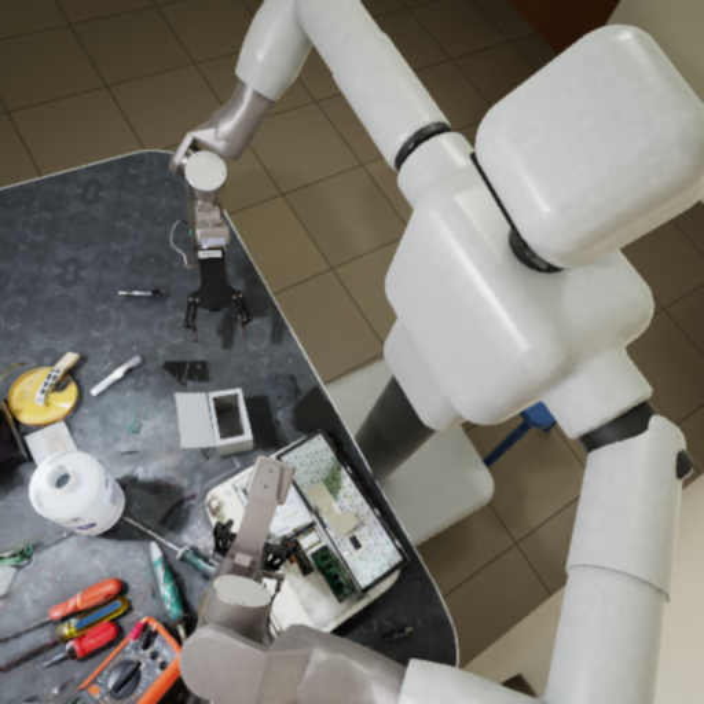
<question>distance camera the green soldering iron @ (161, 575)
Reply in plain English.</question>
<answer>Depth: 84.8 cm.</answer>
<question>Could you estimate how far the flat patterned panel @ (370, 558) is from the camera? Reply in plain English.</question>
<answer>The depth is 90.2 cm.</answer>
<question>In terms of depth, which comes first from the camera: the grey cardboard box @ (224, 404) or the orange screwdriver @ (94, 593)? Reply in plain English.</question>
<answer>The orange screwdriver is nearer the lens.</answer>
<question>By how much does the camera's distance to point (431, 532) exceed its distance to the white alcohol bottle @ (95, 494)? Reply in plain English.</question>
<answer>Estimated 71.7 cm.</answer>
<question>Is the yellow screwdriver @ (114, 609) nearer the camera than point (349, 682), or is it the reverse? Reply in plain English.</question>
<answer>Point (349, 682), it seems.</answer>
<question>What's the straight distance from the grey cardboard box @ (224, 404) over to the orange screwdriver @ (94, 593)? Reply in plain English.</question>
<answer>Best guess: 33.5 cm.</answer>
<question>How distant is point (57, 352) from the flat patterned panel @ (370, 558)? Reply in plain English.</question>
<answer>The distance is about 63.1 cm.</answer>
